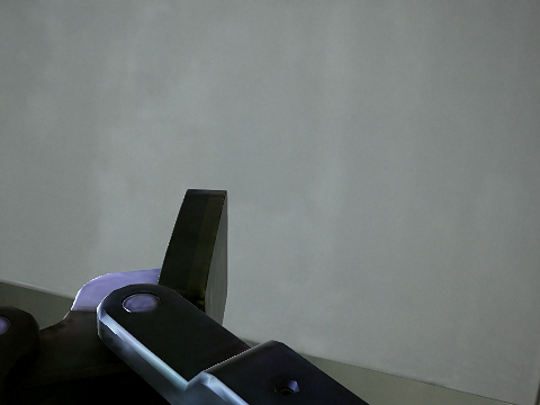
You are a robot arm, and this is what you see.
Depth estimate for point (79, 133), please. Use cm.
Relative to the camera, point (79, 133) sits at a depth of 33.2 cm.
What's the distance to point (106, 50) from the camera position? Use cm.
The range from the camera to point (106, 50) is 31.4 cm.
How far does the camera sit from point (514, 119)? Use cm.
The depth of point (514, 119) is 27.3 cm.
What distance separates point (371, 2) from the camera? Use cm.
From where the picture was taken, point (371, 2) is about 27.5 cm away.
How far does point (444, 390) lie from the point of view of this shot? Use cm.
The estimated depth of point (444, 390) from the camera is 120.3 cm.
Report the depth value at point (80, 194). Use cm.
Looking through the camera, point (80, 194) is about 34.3 cm away.
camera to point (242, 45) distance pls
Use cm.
The range from the camera to point (242, 45) is 29.5 cm.
